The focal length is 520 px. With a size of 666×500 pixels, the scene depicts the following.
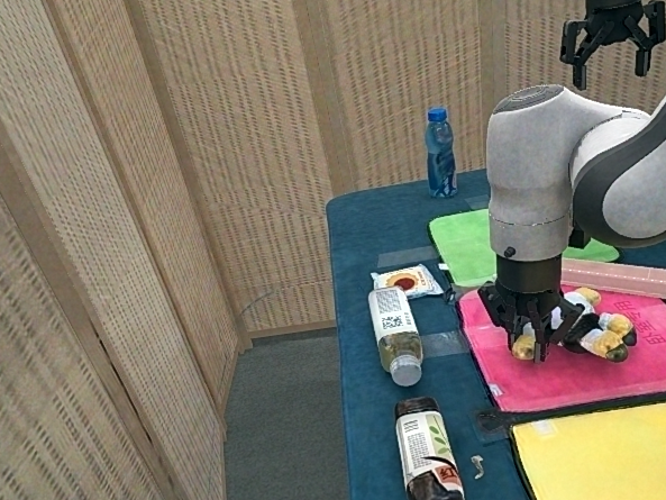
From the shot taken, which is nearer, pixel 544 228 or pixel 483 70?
pixel 544 228

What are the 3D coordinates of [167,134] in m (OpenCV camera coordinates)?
(-0.516, -0.361, 1.658)

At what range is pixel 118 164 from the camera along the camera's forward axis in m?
1.291

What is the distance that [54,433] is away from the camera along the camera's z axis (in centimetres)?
75.8

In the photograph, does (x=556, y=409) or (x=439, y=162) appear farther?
(x=439, y=162)

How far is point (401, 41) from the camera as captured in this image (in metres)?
1.558

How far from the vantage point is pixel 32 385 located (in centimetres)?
72.4

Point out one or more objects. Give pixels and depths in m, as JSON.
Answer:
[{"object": "pink case", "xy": [631, 275], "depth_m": 0.803}, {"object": "clear bottle", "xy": [398, 317], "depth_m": 0.766}, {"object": "dark brown bottle", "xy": [427, 470], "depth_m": 0.531}]

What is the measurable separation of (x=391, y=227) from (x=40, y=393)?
0.734 metres

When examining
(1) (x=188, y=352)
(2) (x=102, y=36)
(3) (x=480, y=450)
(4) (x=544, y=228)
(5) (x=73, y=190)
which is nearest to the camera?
(4) (x=544, y=228)

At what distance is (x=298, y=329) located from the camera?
2.054 meters

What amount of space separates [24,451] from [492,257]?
0.809 metres

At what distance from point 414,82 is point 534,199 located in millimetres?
1152

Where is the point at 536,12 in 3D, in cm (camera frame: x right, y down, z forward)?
(57.9, -67.3, 151.5)

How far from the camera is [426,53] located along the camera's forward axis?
1.577 m

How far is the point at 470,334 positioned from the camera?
79.0 cm

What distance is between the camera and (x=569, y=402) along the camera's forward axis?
642 millimetres

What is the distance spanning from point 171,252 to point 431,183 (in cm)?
77.3
